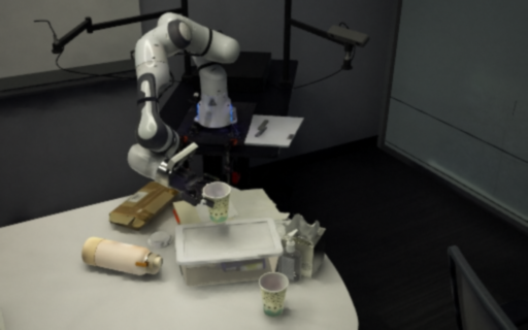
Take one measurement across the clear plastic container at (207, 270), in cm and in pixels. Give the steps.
Actual size ≈ 29.5 cm
Opposite edges: (183, 276), (276, 267)
Apparent size = √((276 - 183)² + (276 - 267)²) = 93 px
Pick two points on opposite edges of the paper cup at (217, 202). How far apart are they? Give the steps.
Actual size ≈ 13.5 cm
Opposite edges: (217, 181), (217, 223)
Apparent size = 223 - 181 = 42 px
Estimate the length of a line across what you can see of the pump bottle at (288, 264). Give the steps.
Actual size ≈ 7.0 cm
Opposite edges: (279, 264), (301, 265)
Apparent size = √((301 - 279)² + (265 - 264)²) = 22 px
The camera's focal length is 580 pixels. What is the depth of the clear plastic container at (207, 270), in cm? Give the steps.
Distance from the camera = focal length · actual size / apparent size = 580 · 29.5 / 93 = 184.0 cm
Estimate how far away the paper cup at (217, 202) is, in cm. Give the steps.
Distance from the camera = focal length · actual size / apparent size = 580 · 13.5 / 42 = 186.4 cm
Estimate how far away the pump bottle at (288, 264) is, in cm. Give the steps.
Distance from the camera = focal length · actual size / apparent size = 580 · 7.0 / 22 = 184.5 cm
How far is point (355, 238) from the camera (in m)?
3.298
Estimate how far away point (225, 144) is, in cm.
232.6
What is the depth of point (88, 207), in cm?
224.1
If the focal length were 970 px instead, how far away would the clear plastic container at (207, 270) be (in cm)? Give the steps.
Distance from the camera = focal length · actual size / apparent size = 970 · 29.5 / 93 = 307.7 cm
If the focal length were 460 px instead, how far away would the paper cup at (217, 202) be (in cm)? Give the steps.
Distance from the camera = focal length · actual size / apparent size = 460 · 13.5 / 42 = 147.9 cm
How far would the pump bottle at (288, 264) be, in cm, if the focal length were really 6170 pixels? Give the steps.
Distance from the camera = focal length · actual size / apparent size = 6170 · 7.0 / 22 = 1963.2 cm
